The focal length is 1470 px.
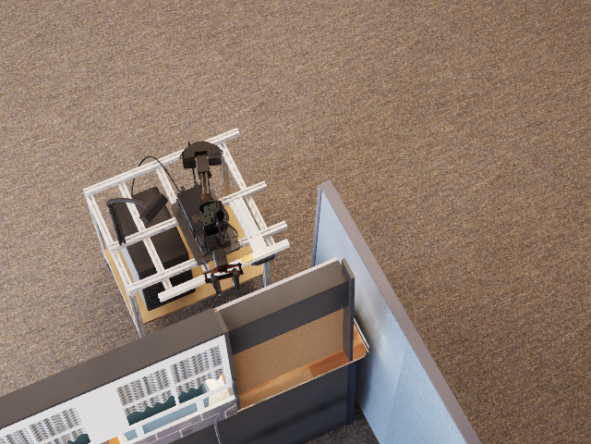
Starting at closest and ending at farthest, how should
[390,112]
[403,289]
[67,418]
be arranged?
[67,418]
[403,289]
[390,112]

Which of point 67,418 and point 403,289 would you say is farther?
point 403,289

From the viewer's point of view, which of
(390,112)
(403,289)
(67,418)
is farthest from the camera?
(390,112)

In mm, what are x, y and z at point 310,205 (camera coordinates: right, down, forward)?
(50, -54, 4860)

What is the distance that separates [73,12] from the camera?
5.249m

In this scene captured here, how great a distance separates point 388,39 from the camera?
5.163m

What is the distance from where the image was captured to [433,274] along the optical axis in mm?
4733

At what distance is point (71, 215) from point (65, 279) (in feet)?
0.778

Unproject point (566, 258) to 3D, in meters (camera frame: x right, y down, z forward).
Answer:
(0.876, 0.118, 4.748)

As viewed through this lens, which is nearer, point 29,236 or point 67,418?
point 67,418

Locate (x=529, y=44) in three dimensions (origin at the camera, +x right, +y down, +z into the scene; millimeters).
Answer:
(819, -619, 5138)

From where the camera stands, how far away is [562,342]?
4.611 m

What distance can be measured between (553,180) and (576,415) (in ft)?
2.705

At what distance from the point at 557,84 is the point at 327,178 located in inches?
34.42

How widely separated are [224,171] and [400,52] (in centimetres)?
94.1

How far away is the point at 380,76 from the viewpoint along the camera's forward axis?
509.1 centimetres

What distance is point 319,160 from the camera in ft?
16.208

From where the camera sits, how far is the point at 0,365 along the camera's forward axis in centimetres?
462.0

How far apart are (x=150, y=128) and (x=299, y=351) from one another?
54.17 inches

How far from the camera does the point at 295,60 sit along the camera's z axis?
5130mm

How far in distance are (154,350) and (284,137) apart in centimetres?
163.9

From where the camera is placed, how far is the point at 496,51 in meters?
5.128

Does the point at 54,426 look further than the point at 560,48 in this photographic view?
No
